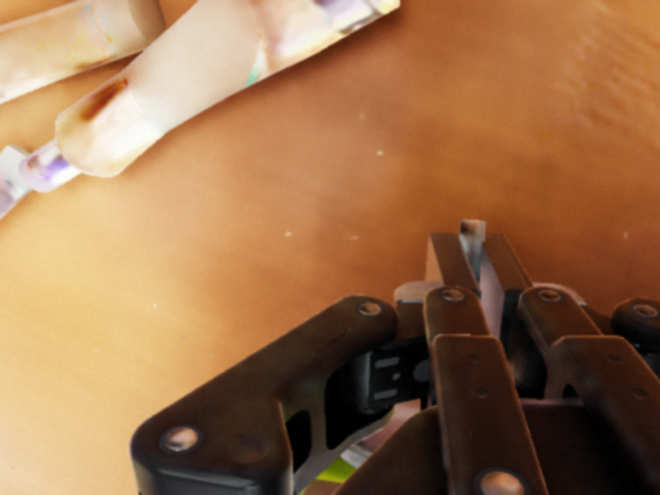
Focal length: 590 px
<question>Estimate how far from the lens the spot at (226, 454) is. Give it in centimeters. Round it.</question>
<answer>around 9 cm</answer>
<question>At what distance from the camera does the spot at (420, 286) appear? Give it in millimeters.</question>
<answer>around 142 mm</answer>
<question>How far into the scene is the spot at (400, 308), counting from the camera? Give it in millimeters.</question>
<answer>around 133 mm</answer>
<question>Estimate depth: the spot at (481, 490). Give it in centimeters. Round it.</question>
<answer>around 7 cm</answer>
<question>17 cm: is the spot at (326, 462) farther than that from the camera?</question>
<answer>no</answer>
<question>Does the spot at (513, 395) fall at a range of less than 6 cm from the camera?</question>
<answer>no</answer>
